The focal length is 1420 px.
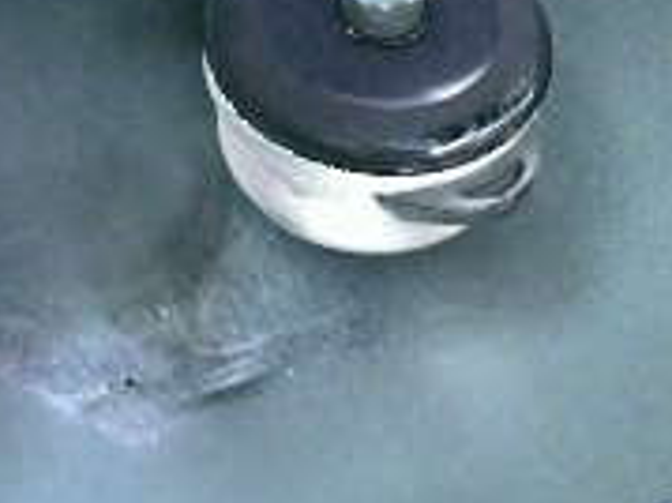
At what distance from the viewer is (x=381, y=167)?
0.458m

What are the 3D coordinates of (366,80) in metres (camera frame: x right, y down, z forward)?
(0.010, -0.055, 0.466)

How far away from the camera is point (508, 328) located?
0.499 meters

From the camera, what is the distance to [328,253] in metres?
0.514

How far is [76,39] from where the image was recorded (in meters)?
0.567

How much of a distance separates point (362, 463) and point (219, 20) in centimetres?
15.3

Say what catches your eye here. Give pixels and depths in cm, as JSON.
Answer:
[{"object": "white pot", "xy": [373, 208], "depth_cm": 48.0}, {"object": "cookware", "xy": [358, 58], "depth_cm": 47.1}]

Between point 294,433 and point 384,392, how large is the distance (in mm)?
34

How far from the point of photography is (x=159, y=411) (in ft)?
1.561

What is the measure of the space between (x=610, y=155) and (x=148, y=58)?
0.182 meters

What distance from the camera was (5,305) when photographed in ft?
1.630

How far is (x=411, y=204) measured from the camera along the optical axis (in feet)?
1.535

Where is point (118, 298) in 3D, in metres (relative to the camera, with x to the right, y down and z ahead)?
(-0.074, 0.016, 0.500)

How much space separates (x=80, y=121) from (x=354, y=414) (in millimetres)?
157

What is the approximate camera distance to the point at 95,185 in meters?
0.527
